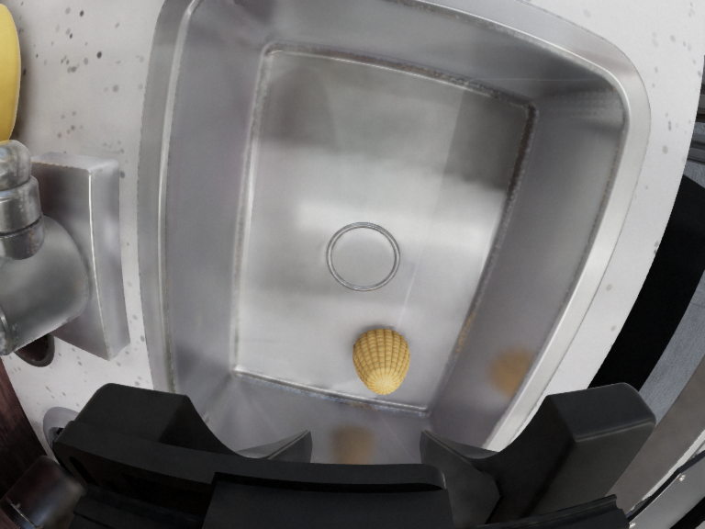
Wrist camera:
Question: If I'm looking through this camera, how far away is the yellow corn located at 380,372, in cm? Reply in plain English.
Answer: The depth is 18.2 centimetres.

Question: the point at 453,459 further from lens than the point at 134,298
Answer: No

Question: Quick one: depth of the point at 43,31, in cm? Reply in plain English.
Answer: It's about 9.2 centimetres away.

Question: is the point at 196,7 closer than 20 centimetres to the camera
Answer: Yes

Question: Taking depth into account, what's the distance between the yellow corn located at 380,372 and the point at 134,298, in cm? Reply in plain English.
Answer: My estimate is 12.6 centimetres.

Question: The point at 270,118 vs the point at 271,264: is the first one nearer the camera?
Answer: Yes

Question: The point at 501,210: less than 10 centimetres from camera?
Answer: No

